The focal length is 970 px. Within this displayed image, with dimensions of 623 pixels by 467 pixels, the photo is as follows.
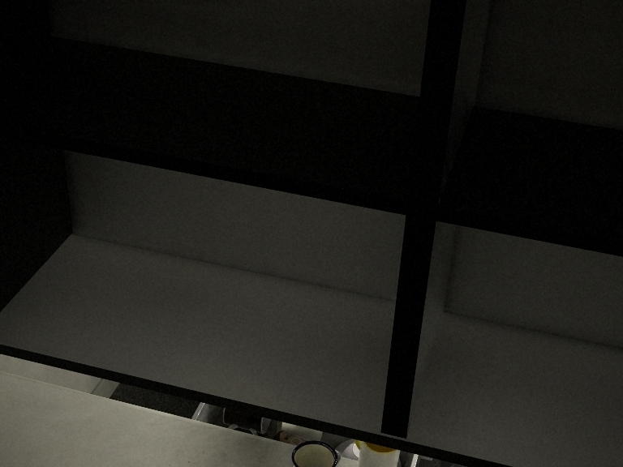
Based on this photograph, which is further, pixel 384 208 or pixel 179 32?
pixel 179 32

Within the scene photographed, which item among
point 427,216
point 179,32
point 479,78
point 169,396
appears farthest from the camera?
point 169,396

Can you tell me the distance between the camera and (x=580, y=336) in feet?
4.475

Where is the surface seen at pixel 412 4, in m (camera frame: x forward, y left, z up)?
(1.182, -0.123, 0.278)

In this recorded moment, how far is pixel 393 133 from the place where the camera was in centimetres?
113.1

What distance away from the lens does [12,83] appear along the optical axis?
47.11 inches

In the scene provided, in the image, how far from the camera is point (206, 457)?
2.056m

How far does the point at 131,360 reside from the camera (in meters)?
1.293

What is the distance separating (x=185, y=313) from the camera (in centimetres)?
138.0

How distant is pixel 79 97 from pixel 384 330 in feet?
1.711

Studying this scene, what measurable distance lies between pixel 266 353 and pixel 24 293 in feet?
1.218

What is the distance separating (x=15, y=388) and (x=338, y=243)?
1.120 metres

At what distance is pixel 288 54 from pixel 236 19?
0.081 m

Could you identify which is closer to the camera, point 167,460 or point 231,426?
point 167,460

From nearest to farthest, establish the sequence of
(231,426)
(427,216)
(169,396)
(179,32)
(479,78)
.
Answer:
(427,216)
(479,78)
(179,32)
(231,426)
(169,396)

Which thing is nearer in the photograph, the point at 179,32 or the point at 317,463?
the point at 179,32

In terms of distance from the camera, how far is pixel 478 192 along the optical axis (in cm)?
102.8

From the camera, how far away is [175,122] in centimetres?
113.1

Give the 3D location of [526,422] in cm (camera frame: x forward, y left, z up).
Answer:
(122.7, -27.1, -23.8)

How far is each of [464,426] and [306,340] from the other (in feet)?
0.831

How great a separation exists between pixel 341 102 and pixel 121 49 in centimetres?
31.7

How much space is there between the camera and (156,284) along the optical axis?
1.434 metres

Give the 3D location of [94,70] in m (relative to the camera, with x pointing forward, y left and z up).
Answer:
(1.238, 0.276, 0.208)
